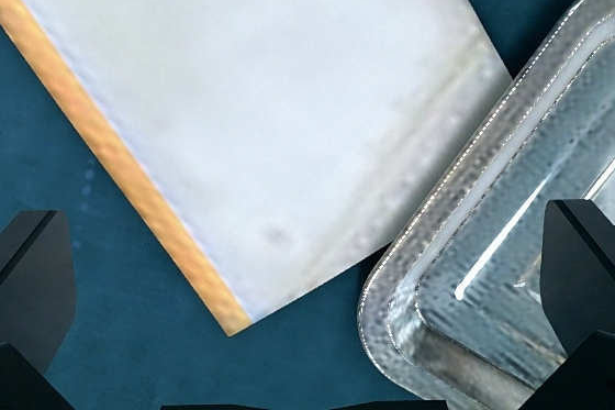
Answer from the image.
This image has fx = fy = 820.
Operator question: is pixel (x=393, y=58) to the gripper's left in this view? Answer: no
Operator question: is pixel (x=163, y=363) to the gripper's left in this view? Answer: yes
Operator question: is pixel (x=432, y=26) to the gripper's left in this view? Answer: no
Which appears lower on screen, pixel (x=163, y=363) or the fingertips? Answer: pixel (x=163, y=363)
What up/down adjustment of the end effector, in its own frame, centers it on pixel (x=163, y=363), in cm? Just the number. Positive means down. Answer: 12.5
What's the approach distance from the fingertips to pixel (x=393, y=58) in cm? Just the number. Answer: 15.2
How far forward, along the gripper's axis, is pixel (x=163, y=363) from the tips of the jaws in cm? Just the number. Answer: 15.5
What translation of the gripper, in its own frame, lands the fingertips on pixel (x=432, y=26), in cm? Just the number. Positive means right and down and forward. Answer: [4.4, -1.5, 15.2]
